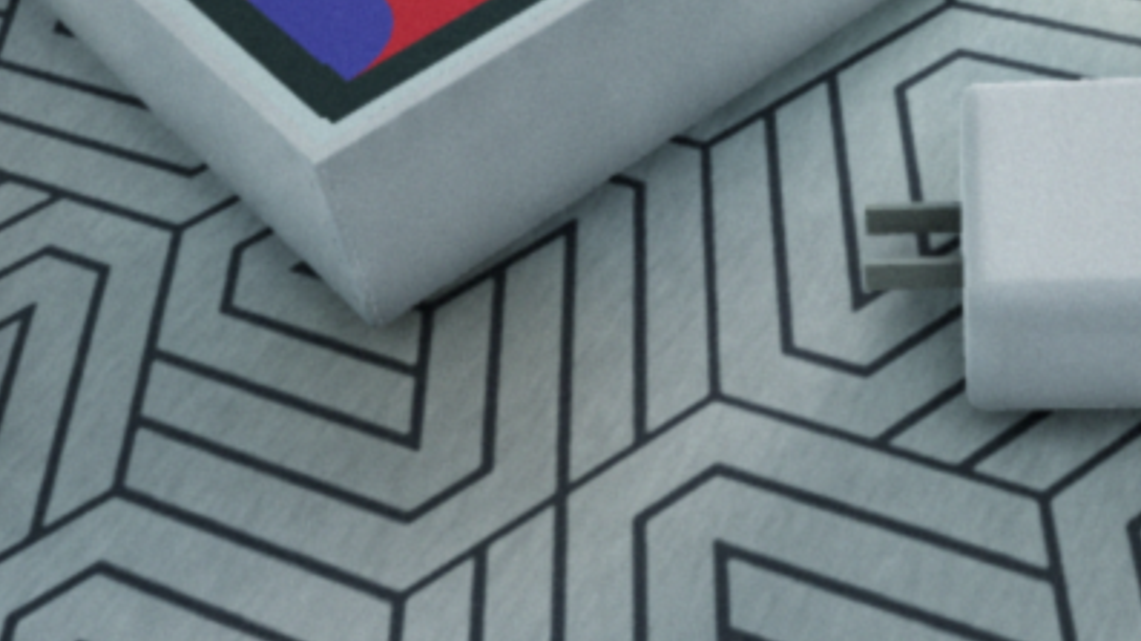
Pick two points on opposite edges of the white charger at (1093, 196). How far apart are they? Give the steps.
Physical size: about 5.4 cm
Edges: (1093, 81), (1093, 408)
Size in the image = 408 - 81 = 327 px
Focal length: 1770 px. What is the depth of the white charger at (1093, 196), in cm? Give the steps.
Distance = focal length * physical size / size in the image = 1770 * 5.4 / 327 = 29.2 cm
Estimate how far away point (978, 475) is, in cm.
27.8
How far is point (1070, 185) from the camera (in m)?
0.28
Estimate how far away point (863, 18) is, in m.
0.35
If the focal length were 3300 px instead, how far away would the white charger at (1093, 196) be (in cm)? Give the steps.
Distance = focal length * physical size / size in the image = 3300 * 5.4 / 327 = 54.5 cm
